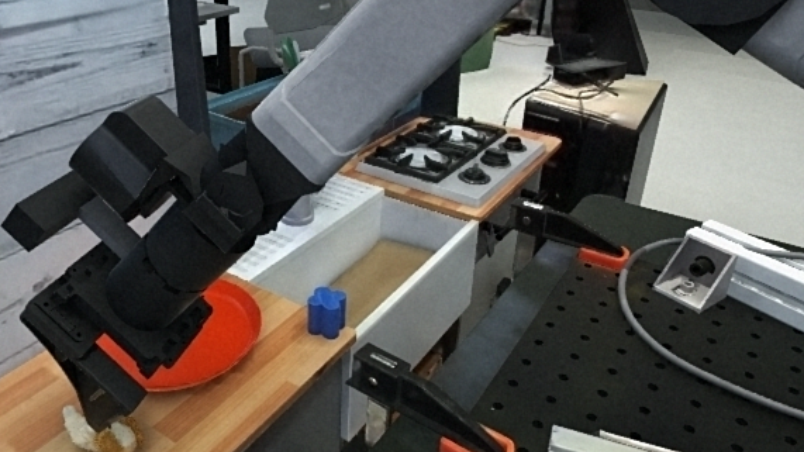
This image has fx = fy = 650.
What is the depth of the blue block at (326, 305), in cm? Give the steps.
True size ~ 5.3 cm
Edge pixels: (326, 287), (326, 337)
Size in pixels = 337 - 287 = 50 px
Distance = focal length * true size / size in pixels = 650 * 5.3 / 50 = 68.9 cm
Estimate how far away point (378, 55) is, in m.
0.320
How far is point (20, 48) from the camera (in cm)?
57.3
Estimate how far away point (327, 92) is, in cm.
33.5
